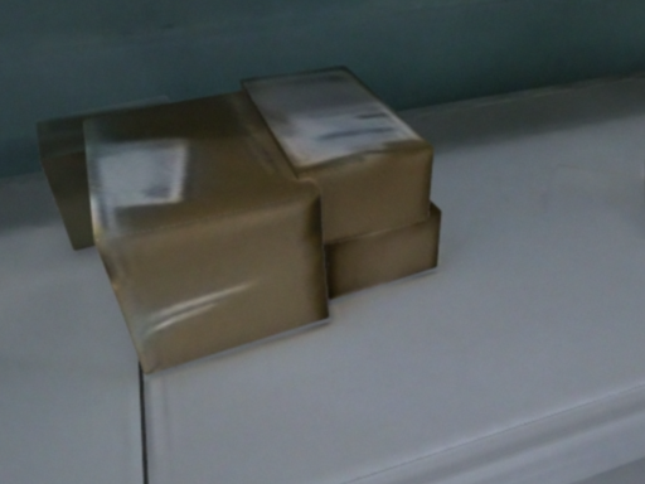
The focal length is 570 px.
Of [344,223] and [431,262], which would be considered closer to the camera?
[344,223]

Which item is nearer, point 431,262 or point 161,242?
point 161,242

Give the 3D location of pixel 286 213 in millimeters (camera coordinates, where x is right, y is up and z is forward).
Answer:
(-19, 15, 306)

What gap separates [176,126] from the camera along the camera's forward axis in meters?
0.374

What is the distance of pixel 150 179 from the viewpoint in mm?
319

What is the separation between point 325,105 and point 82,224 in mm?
201

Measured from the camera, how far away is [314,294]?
348 millimetres

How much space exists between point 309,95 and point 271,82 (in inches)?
1.48

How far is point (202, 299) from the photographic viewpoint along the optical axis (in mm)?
318

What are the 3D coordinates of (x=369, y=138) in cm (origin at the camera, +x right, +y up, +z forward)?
(2.8, 6.3, 34.2)

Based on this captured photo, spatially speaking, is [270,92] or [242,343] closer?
[242,343]

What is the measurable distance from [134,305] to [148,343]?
2.9 centimetres

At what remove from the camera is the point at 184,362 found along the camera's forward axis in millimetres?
339

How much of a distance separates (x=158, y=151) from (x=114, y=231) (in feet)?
0.276

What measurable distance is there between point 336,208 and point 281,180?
39 mm

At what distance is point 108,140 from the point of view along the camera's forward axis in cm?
36.1

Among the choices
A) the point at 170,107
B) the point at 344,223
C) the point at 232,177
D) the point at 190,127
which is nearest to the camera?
the point at 232,177

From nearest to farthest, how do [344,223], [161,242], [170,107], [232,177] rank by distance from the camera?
1. [161,242]
2. [232,177]
3. [344,223]
4. [170,107]

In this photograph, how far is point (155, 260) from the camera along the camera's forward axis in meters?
0.292

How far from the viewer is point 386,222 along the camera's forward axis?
35.1 cm

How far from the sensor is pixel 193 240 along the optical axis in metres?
0.294

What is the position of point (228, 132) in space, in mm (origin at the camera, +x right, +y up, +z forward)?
(-60, 70, 364)

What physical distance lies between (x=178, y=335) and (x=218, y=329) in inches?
0.91
